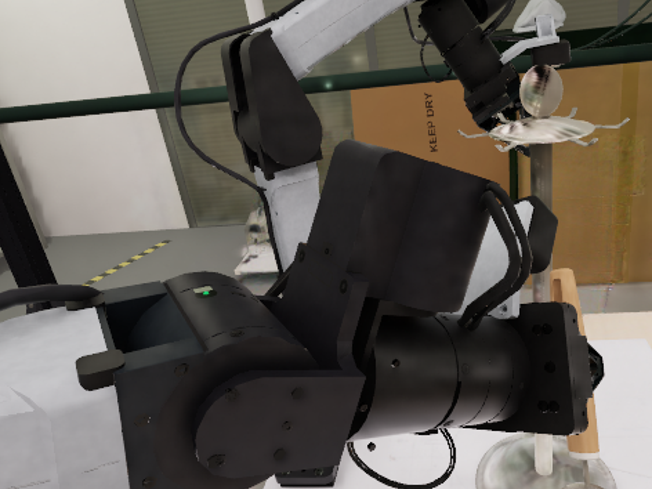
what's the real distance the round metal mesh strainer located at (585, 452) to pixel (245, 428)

Around 24.9 cm

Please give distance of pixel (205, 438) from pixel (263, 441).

Around 2.0 cm

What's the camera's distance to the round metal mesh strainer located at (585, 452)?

Around 31.8 cm

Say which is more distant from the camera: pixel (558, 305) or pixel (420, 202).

Pixel (558, 305)

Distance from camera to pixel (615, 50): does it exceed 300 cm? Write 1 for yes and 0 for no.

0

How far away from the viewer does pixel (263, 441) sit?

Around 17.8 cm

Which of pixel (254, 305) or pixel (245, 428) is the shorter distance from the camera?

Pixel (245, 428)

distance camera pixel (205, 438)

Around 16.8 cm

